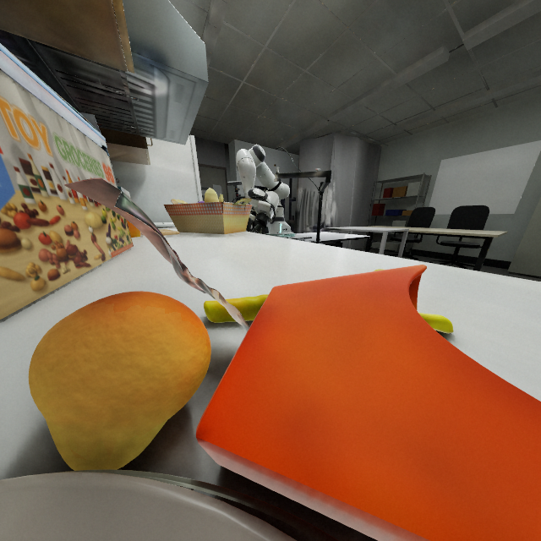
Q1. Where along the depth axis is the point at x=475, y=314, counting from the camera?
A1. 10.6 cm

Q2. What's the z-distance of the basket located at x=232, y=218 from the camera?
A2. 57.8 cm

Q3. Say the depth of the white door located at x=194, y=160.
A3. 175.3 cm

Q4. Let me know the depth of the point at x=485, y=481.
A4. 1.8 cm

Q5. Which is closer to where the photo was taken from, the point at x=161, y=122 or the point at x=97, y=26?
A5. The point at x=97, y=26

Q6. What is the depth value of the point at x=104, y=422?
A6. 3.1 cm

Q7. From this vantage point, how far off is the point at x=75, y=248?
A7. 16.7 cm

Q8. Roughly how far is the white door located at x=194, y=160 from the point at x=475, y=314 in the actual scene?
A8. 222.1 cm

